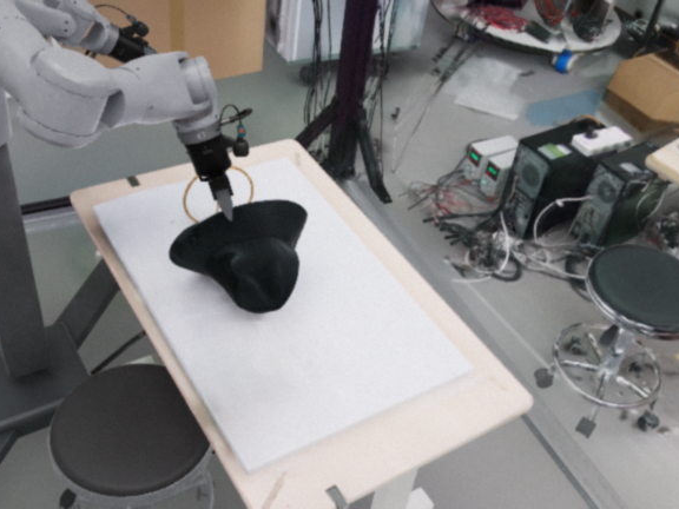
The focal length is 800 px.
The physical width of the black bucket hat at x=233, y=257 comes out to 0.2 m.
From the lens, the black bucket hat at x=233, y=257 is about 1.5 m away.
